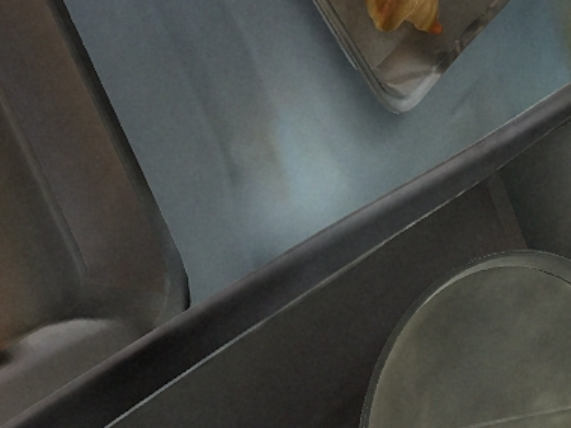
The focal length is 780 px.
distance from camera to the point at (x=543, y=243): 537 mm.
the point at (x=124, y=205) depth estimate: 311 mm.
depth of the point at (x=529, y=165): 528 mm.
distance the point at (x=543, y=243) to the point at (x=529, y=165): 54 mm.
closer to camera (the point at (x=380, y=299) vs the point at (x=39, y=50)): The point at (x=39, y=50).
